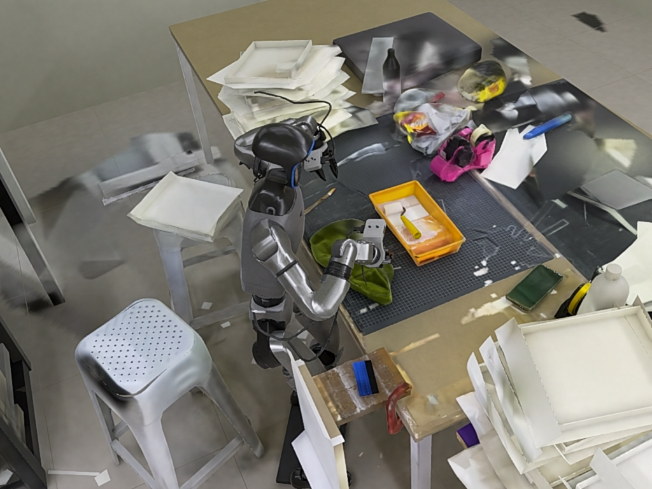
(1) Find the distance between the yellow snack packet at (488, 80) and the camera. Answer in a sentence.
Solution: From the viewpoint of this photo, the yellow snack packet at (488, 80) is 2.46 m away.
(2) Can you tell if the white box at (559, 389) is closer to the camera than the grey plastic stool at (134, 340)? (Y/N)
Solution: Y.
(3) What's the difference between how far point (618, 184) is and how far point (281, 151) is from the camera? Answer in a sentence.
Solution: From the camera, point (618, 184) is more distant than point (281, 151) by 0.53 m.
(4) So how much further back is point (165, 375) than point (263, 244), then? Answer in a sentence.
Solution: The extra depth of point (165, 375) over point (263, 244) is 0.33 m.
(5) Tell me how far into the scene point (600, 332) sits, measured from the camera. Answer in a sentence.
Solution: The distance from the camera to point (600, 332) is 1.38 m.
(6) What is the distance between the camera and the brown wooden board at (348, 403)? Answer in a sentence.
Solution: The picture puts the brown wooden board at (348, 403) at a depth of 1.52 m.
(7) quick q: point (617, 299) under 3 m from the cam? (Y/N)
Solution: Y.
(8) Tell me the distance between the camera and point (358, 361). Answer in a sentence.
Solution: Point (358, 361) sits 1.60 m from the camera.
